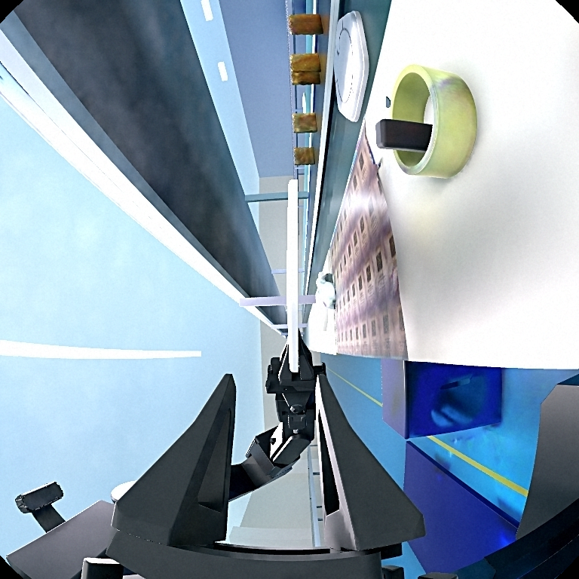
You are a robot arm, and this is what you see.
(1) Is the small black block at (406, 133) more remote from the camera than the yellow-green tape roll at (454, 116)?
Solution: yes
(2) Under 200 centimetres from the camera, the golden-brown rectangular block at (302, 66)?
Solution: yes
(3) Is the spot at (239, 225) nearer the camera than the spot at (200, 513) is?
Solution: no
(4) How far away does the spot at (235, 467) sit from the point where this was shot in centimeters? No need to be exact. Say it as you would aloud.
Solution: fifty-nine centimetres
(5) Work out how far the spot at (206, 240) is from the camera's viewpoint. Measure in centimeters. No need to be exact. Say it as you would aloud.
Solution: one hundred six centimetres
